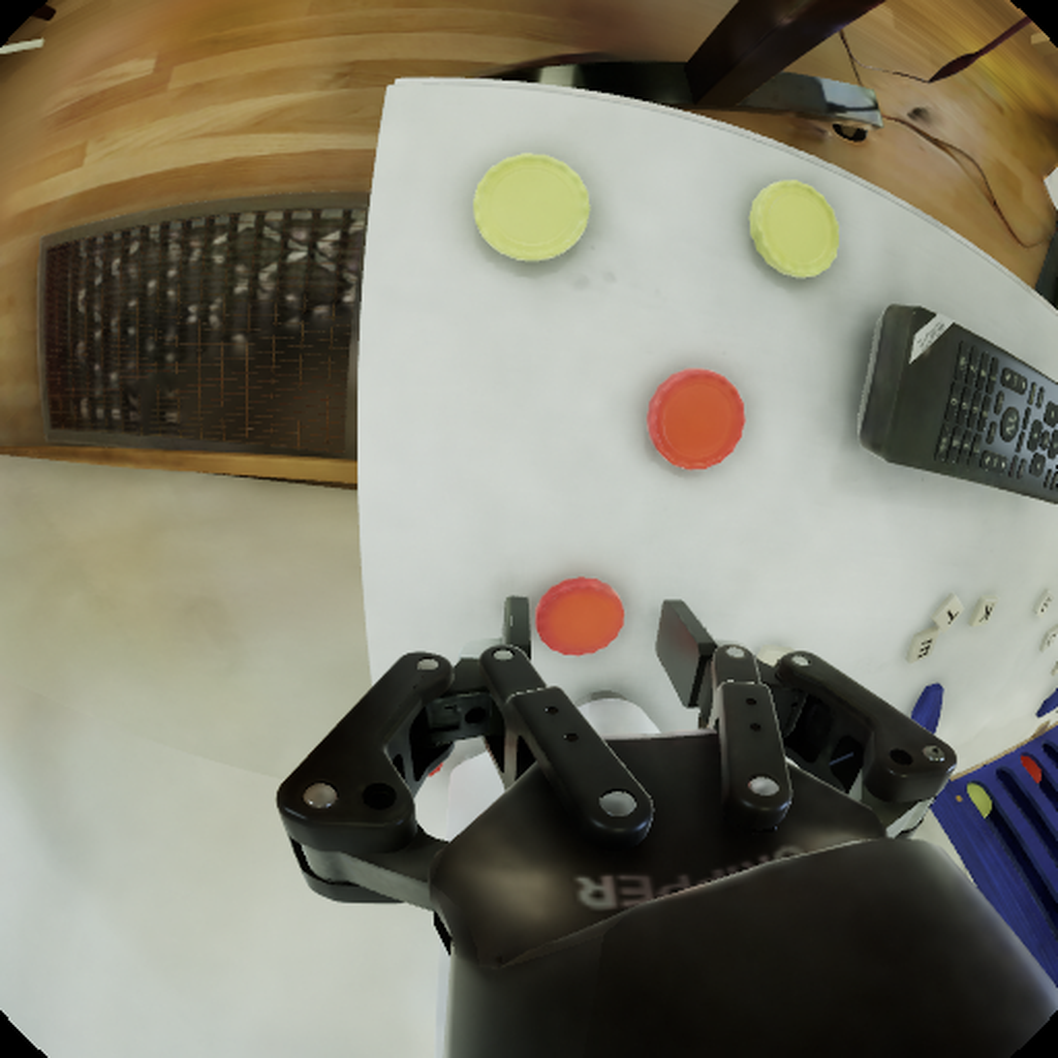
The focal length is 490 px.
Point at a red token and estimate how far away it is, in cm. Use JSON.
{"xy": [575, 608], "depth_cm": 17.3}
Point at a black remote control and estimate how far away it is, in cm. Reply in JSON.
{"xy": [914, 372], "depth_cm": 11.9}
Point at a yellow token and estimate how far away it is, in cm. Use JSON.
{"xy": [804, 236], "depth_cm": 11.9}
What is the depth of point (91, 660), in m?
0.34
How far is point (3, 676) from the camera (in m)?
0.27
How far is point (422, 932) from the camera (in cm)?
22.2
